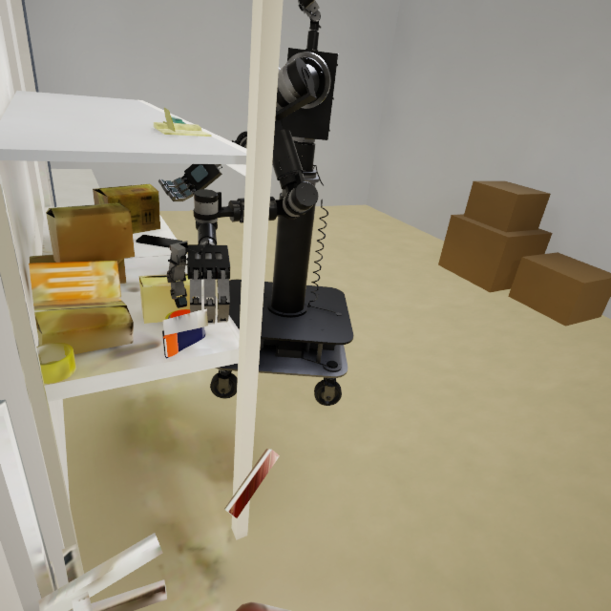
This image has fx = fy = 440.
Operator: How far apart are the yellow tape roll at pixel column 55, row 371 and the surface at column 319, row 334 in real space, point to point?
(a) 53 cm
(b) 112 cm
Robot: (b) 112 cm
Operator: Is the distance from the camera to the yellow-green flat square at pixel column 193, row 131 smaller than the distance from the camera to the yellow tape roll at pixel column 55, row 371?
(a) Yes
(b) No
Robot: (b) No
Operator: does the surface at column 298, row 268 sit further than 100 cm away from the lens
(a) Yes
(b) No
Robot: (a) Yes
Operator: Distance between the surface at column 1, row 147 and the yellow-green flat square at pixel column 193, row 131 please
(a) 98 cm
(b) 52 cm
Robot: (b) 52 cm
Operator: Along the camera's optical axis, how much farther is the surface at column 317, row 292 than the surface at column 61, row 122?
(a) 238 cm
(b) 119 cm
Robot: (b) 119 cm
